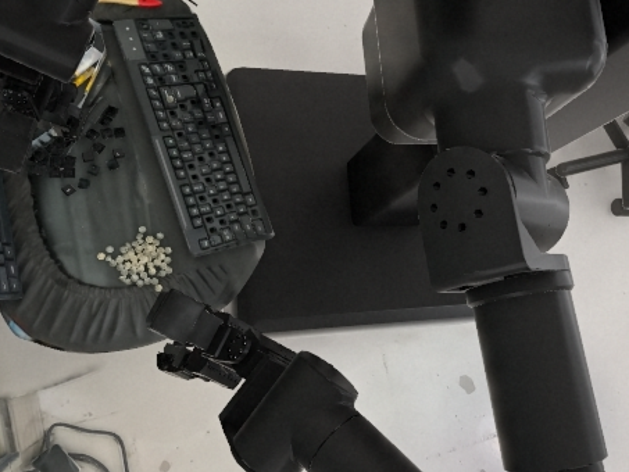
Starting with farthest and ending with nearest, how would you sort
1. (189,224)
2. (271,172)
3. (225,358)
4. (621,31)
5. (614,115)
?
1. (271,172)
2. (189,224)
3. (614,115)
4. (225,358)
5. (621,31)

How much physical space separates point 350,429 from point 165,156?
66.9 cm

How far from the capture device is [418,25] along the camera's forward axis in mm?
561

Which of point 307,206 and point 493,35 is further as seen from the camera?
point 307,206

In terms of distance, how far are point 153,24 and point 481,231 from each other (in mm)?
862

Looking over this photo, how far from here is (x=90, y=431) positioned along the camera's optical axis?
1423 millimetres

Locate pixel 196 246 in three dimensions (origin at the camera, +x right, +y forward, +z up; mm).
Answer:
(-193, 1118, -17)

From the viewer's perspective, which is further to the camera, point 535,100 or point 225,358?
point 225,358

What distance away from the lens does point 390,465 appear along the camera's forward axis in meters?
0.59

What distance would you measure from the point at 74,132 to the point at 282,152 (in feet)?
1.50

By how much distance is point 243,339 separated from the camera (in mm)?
721

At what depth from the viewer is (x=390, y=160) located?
1.16 meters

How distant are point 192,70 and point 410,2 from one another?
2.207 feet

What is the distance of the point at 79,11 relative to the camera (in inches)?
29.63

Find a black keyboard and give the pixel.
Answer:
(217,152)

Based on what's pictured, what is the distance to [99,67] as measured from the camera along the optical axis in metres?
1.14

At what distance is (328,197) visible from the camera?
4.552ft

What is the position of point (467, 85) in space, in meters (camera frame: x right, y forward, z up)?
(0.129, 0.544, 0.128)
